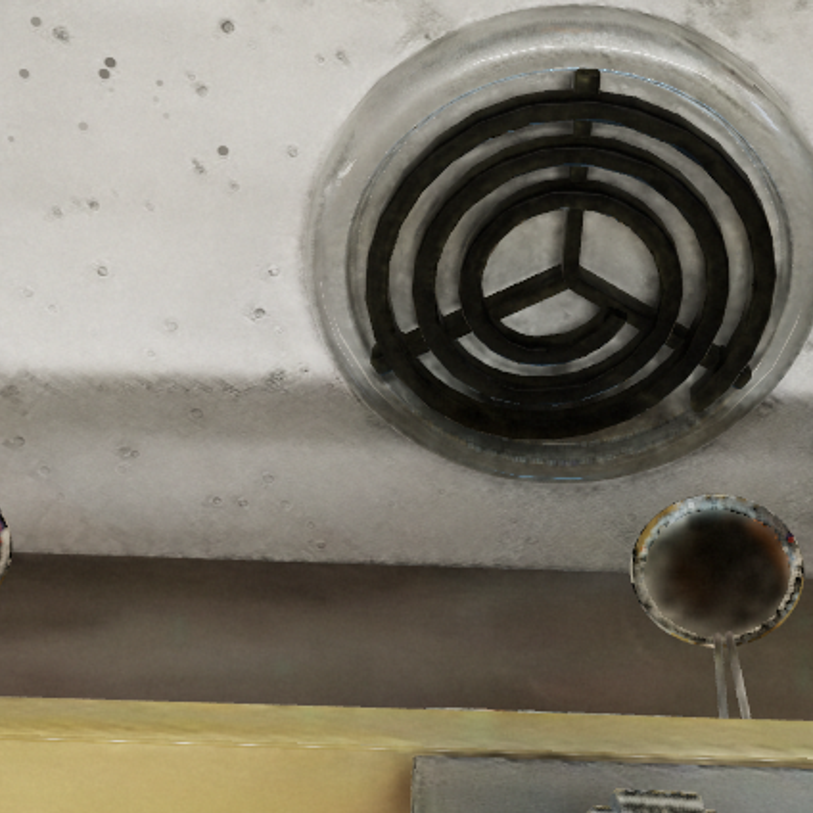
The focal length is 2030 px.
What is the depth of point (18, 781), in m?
0.308
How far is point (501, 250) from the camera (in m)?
0.518
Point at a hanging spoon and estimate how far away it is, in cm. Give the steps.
Location: (723, 593)
Edge pixels: (674, 636), (799, 548)
Size in pixels = sqrt((799 - 674)^2 + (636 - 548)^2) = 153 px
True size: about 3.9 cm
Distance = focal length * true size / size in pixels = 2030 * 3.9 / 153 = 51.7 cm
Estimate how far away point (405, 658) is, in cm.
56.2
